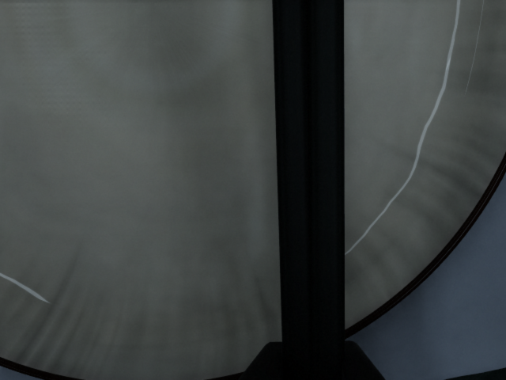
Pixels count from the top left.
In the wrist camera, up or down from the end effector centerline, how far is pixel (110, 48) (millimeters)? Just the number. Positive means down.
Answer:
-47
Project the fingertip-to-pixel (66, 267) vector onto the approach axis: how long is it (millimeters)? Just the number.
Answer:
44
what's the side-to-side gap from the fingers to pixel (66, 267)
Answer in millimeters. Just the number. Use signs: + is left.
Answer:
64
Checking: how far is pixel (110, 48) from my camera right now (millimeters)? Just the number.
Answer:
152
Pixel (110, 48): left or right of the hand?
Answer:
left
